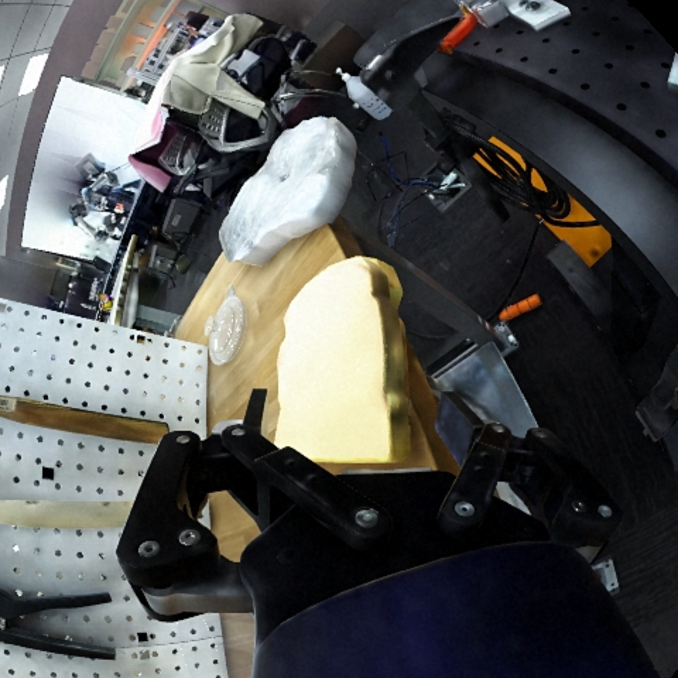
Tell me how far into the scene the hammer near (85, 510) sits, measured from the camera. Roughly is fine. 0.22 meters
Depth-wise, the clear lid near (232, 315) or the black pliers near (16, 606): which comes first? the black pliers
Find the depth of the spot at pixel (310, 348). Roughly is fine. 0.23 meters
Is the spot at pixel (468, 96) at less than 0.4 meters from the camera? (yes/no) yes
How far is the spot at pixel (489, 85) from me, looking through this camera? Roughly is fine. 0.17 meters
